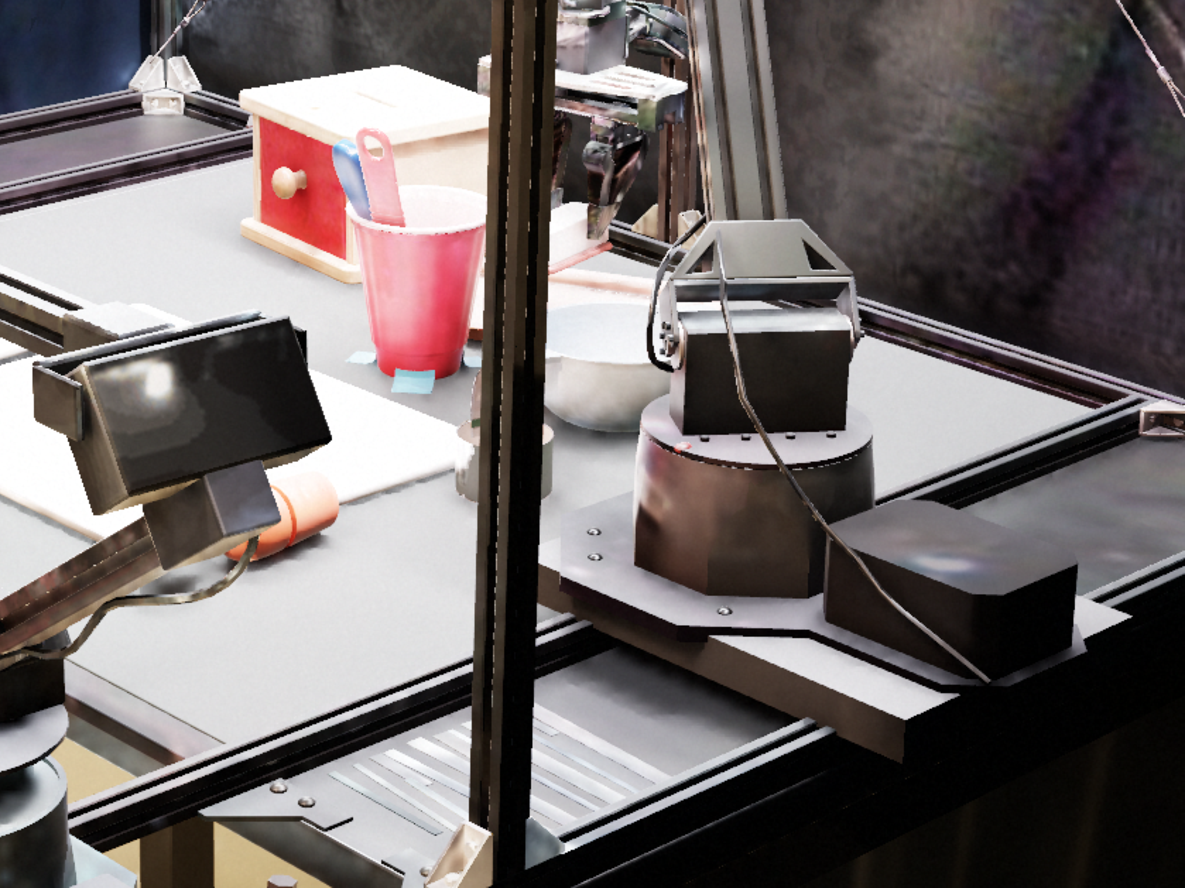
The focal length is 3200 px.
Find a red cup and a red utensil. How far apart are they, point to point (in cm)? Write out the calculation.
Red cup: at (421, 266), depth ≈ 205.5 cm
Red utensil: at (383, 211), depth ≈ 204.8 cm
Difference across the image ≈ 4.3 cm
Depth difference = 205.5 - 204.8 = 0.7 cm
Total distance = sqrt(difference across the image^2 + depth difference^2) = sqrt(4.3^2 + 0.7^2) = 4.4 cm
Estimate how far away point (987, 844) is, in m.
2.250
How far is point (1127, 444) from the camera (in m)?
2.006
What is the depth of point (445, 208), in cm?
213.0
